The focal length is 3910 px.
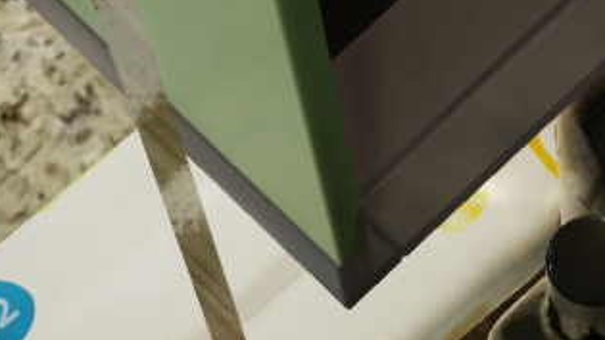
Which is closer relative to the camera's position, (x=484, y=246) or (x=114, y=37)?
(x=114, y=37)

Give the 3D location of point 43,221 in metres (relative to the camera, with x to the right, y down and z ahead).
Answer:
(-0.095, 0.019, 1.433)

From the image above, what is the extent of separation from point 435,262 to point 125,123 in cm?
15.4

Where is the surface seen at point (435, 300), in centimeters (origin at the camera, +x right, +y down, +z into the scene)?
(4.8, 4.7, 141.1)

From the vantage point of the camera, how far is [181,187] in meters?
0.66

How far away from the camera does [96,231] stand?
142.6 cm

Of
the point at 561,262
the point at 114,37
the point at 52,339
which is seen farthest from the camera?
the point at 52,339

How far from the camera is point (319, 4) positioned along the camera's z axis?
0.73 meters

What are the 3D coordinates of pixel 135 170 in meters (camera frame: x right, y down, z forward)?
(-0.061, 0.000, 1.434)

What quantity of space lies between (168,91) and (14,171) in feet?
2.18

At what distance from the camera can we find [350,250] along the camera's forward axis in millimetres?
828

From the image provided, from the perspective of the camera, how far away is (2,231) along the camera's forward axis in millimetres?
1489

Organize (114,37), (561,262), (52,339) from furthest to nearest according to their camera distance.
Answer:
(52,339), (561,262), (114,37)

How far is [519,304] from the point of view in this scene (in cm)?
125.7

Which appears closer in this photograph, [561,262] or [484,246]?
[561,262]

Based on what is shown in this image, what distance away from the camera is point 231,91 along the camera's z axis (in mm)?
781

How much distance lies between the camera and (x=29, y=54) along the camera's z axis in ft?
4.96

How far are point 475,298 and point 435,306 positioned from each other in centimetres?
1.8

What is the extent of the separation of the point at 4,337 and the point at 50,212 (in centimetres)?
5.1

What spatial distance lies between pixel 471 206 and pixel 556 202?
32 millimetres

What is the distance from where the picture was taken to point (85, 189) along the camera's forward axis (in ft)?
4.71

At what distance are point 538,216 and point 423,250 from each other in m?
0.04
